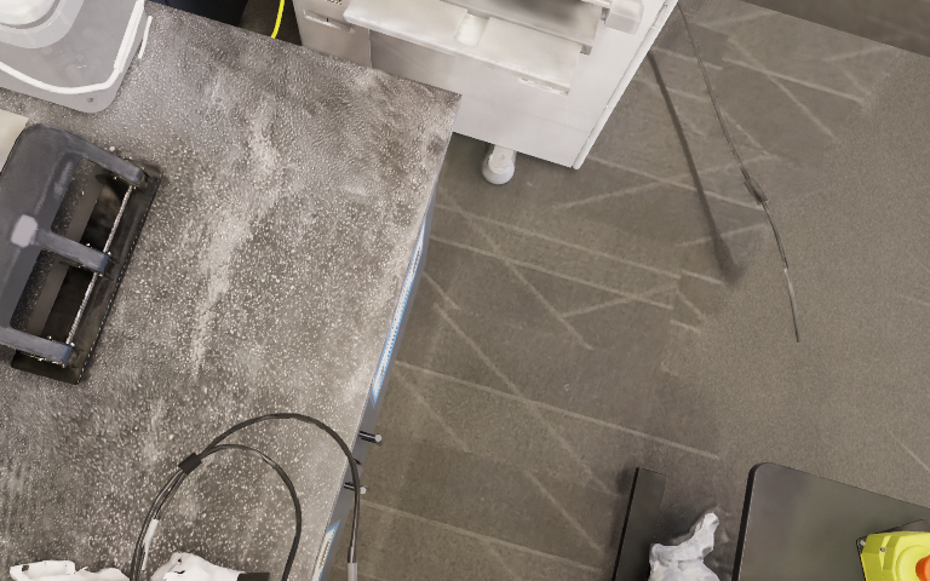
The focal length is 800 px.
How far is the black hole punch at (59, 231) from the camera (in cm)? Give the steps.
Actual span ≈ 23.4 cm
Edge pixels: (14, 348), (93, 144)
Span in pixels = √((93 - 14)² + (348 - 144)²) = 219 px
Depth = focal length × actual span / span in pixels = 800 × 23.4 / 219 = 85.5 cm
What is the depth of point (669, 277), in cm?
190.5
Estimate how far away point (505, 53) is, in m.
0.981
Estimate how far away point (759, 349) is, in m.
1.882
